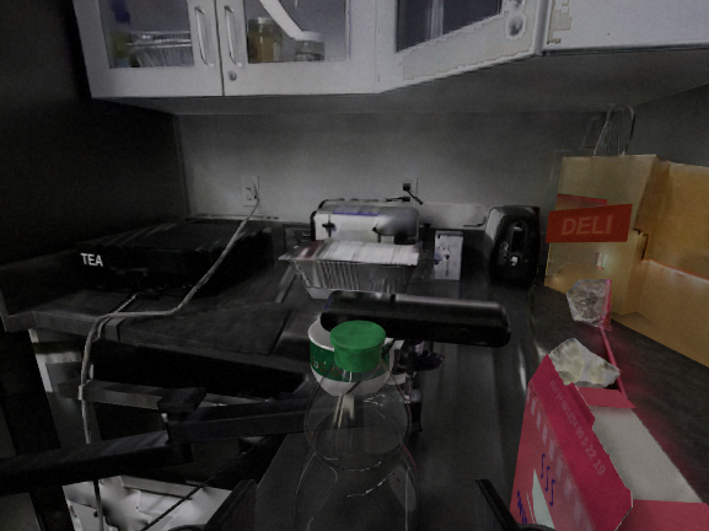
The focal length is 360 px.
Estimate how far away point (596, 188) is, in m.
0.806
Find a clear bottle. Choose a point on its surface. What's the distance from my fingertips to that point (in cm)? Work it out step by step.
Where the fingertips would meet: at (365, 490), depth ≈ 15.5 cm
Clear bottle: at (337, 492), depth ≈ 19.8 cm
Forward = object depth - fingertip depth = 19.8 - 15.5 = 4.3 cm
Right of the fingertips ≈ -1.7 cm
Down from the fingertips ≈ 2.8 cm
Total distance = sqrt(forward^2 + right^2 + down^2) = sqrt(4.3^2 + (-1.7)^2 + 2.8^2) = 5.4 cm
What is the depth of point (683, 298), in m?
0.663
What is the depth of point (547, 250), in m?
1.146
